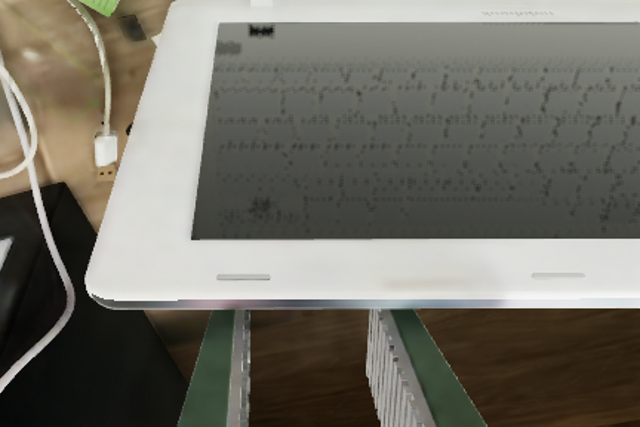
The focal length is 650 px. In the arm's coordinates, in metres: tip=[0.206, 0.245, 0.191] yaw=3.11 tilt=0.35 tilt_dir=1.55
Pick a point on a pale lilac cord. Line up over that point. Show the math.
Pale lilac cord: pixel (64, 320)
Where the gripper would land: (282, 9)
Error right in the image ≈ -0.104 m
Error up in the image ≈ -0.107 m
Image right, in the arm's axes = (cos(yaw), sin(yaw)) = (cos(3.11), sin(3.11)) = (-1.000, 0.032)
Image up, in the arm's axes = (-sin(yaw), cos(yaw)) = (-0.032, -1.000)
Move = error right * image right + error up * image up = -0.104 * (-1.000, 0.032) + (-0.107) * (-0.032, -1.000) = (0.107, 0.104) m
New position = tip + move = (0.206, 0.245) + (0.107, 0.104) = (0.313, 0.349) m
Length of the move = sqrt(0.107^2 + 0.104^2) = 0.149 m
Lined up to begin with (within 0.02 m)? 0.149 >= 0.02, so no
